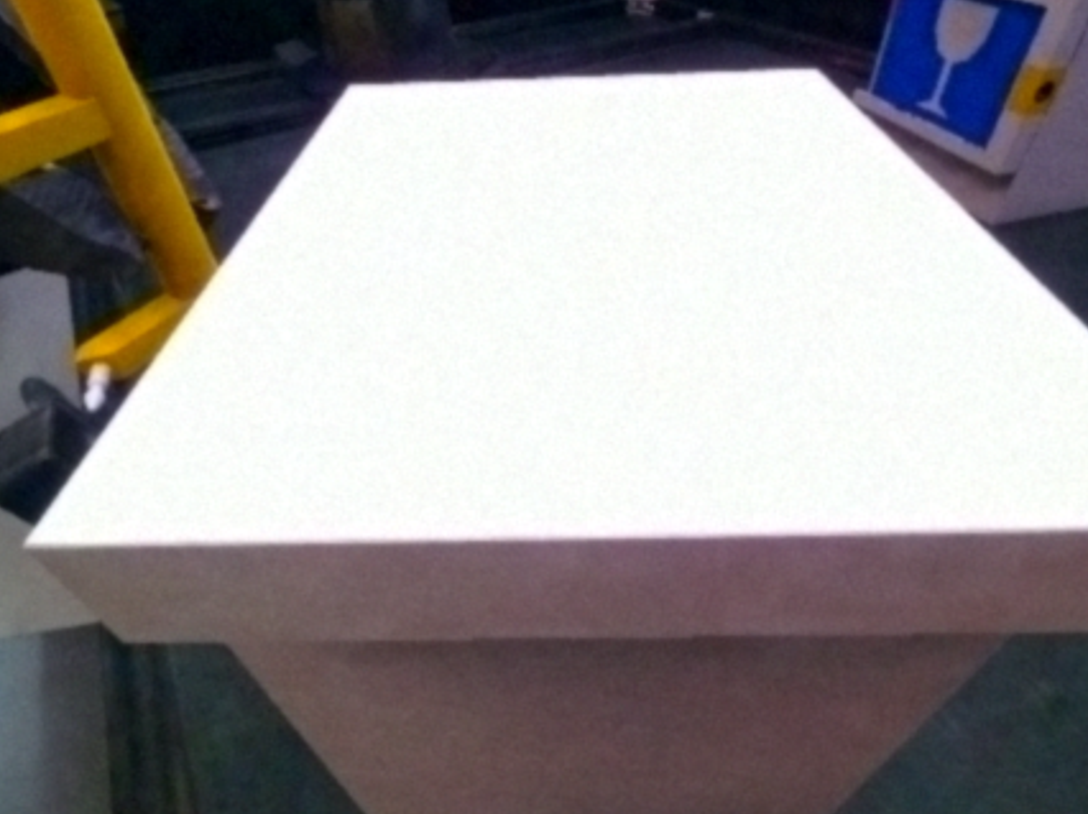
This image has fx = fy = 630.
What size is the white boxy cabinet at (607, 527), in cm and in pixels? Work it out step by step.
Actual size: about 16.5 cm
Edges: (352, 795), (937, 184)
Apparent size = sqrt((937 - 352)^2 + (795 - 184)^2) = 846 px
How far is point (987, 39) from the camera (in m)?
0.390
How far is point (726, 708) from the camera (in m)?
0.110
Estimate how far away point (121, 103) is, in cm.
13.2
